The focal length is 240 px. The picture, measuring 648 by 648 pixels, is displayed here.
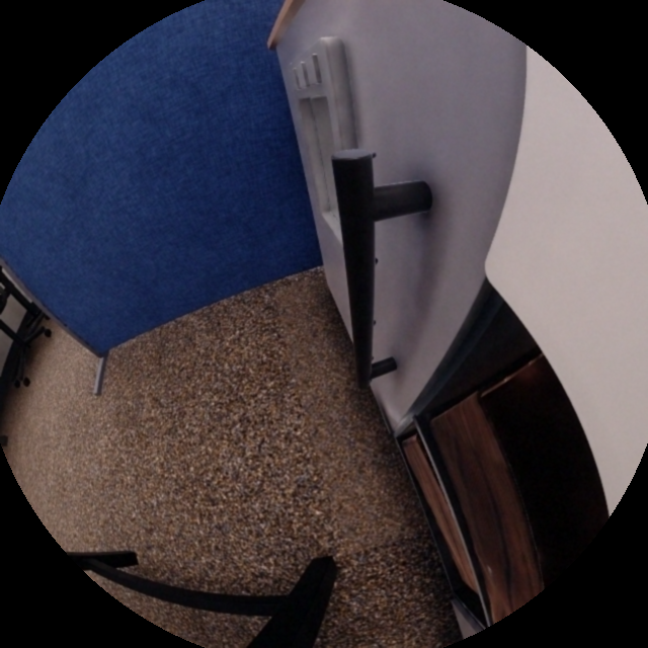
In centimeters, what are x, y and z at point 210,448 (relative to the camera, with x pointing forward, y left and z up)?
(39.1, 22.6, -24.6)

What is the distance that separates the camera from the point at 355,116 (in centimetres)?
10.0

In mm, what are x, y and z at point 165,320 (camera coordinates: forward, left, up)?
(554, 436, 10)

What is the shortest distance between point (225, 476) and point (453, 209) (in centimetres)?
49.2

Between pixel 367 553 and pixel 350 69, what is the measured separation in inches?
21.19

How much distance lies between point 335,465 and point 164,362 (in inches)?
19.44

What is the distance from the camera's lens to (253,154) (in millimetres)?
330

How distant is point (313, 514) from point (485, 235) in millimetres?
428

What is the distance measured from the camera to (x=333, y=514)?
0.301 meters

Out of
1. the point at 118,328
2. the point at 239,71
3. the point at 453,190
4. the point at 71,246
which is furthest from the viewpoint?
the point at 118,328

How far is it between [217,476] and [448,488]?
0.397 metres

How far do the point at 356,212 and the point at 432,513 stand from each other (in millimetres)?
413

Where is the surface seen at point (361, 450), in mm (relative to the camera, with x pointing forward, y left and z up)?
(361, -64, -213)

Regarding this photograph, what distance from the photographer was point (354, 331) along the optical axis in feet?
0.469

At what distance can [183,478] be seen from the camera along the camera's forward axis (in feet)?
1.161

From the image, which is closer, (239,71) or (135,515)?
(239,71)

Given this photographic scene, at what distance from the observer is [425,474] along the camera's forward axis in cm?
24.7

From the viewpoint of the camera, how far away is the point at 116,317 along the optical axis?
0.479 metres

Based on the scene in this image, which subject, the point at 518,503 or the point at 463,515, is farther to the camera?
the point at 463,515

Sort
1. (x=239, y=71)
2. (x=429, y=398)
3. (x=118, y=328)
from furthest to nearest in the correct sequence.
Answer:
(x=118, y=328) → (x=239, y=71) → (x=429, y=398)

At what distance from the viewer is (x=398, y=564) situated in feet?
0.750

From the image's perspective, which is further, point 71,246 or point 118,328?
point 118,328

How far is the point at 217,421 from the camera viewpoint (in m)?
0.422
